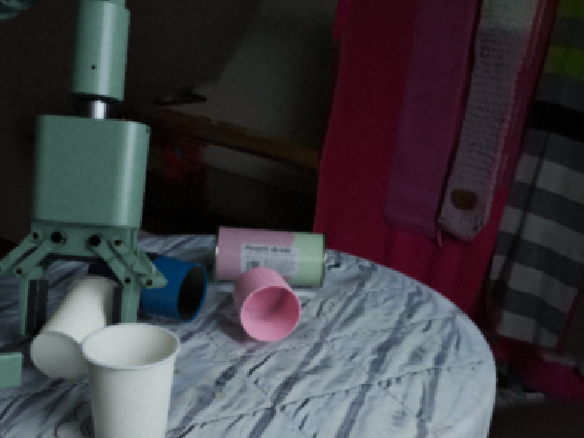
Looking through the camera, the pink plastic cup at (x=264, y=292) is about 826 mm away.
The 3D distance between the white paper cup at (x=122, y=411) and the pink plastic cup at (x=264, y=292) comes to 292 mm.
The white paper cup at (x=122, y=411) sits 557 mm from the camera.
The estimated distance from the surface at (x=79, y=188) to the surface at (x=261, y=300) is 239 mm.
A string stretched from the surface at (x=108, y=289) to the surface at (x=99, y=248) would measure 53 mm.
